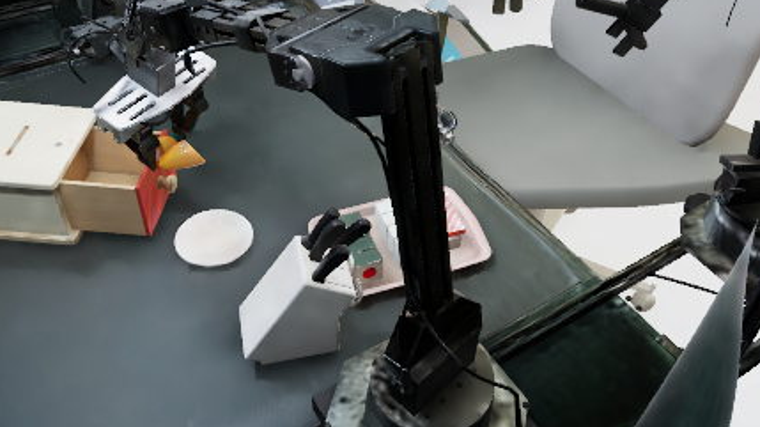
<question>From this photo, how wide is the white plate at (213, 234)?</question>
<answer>10.0 centimetres</answer>
